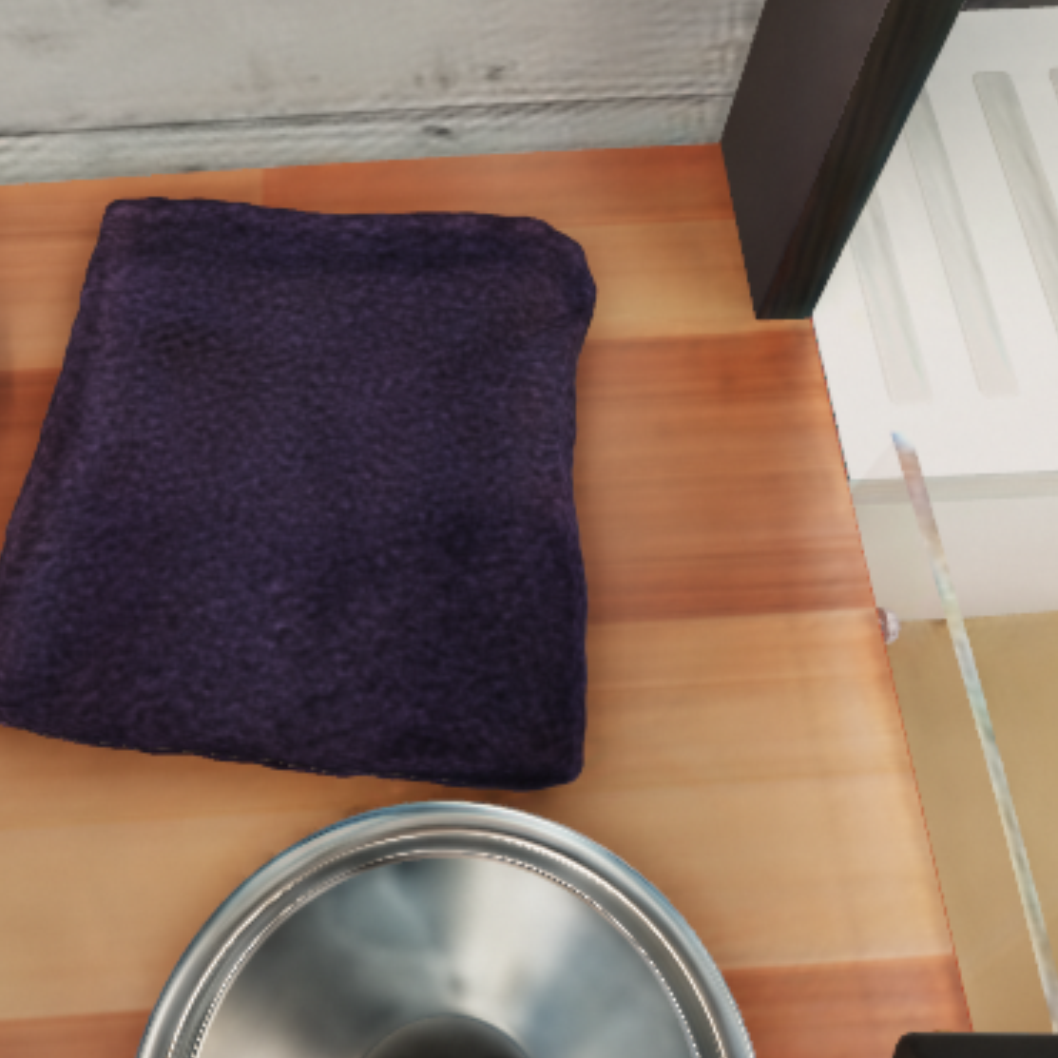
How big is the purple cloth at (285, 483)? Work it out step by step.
Real size ≈ 10.0 cm
Edge pixels: (31, 462), (575, 509)
Size in pixels = √((575 - 31)² + (509 - 462)²) = 546 px
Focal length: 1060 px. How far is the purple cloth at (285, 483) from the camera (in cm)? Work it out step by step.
Depth = focal length × real size / size in pixels = 1060 × 10.0 / 546 = 19.4 cm
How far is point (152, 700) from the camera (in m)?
0.173
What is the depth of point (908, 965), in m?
0.168
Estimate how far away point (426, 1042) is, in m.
0.159
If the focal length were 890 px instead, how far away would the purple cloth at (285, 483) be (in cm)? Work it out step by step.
Depth = focal length × real size / size in pixels = 890 × 10.0 / 546 = 16.3 cm
